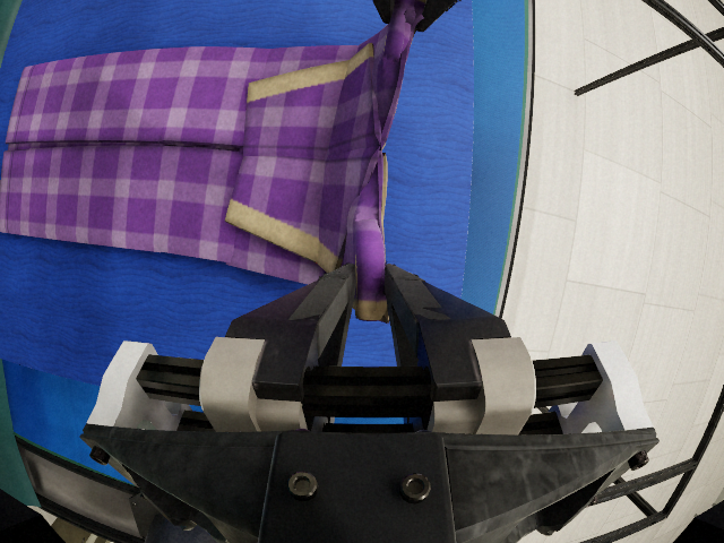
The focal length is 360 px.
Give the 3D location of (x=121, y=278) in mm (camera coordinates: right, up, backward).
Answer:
(-193, -6, -240)

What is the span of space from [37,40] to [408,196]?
0.405 metres

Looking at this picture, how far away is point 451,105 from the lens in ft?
0.789

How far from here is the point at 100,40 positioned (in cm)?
20.5

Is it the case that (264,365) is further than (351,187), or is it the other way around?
(351,187)

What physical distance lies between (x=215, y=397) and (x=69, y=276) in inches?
10.86

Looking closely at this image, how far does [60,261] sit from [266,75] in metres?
0.236

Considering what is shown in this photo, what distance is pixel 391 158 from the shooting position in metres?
0.243

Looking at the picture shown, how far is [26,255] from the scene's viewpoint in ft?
0.744

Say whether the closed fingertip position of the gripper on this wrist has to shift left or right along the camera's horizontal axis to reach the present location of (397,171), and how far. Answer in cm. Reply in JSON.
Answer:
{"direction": "right", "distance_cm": 2.2}

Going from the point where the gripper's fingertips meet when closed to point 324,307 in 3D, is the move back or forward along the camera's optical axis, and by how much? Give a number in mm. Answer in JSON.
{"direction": "back", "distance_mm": 60}

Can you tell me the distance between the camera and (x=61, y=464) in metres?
0.341

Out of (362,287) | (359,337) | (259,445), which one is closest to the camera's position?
(259,445)

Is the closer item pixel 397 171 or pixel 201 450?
pixel 201 450

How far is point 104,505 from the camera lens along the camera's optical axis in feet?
1.240

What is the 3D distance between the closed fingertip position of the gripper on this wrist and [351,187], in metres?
0.046

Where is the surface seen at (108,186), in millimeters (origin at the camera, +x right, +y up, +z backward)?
(-196, 66, -219)

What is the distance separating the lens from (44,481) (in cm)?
36.5

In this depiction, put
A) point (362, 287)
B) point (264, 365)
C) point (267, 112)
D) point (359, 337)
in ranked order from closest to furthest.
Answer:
point (264, 365)
point (362, 287)
point (267, 112)
point (359, 337)

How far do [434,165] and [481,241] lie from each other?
0.457 ft

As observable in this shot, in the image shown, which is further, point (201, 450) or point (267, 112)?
point (267, 112)

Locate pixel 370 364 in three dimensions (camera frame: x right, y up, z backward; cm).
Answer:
(0.6, -7.1, -26.5)

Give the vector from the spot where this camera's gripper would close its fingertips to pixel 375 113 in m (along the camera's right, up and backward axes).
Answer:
(0.003, 0.076, -0.003)

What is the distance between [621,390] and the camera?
0.238ft

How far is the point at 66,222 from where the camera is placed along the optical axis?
0.220 m

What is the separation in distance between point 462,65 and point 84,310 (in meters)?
0.372

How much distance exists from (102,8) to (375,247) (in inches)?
13.35
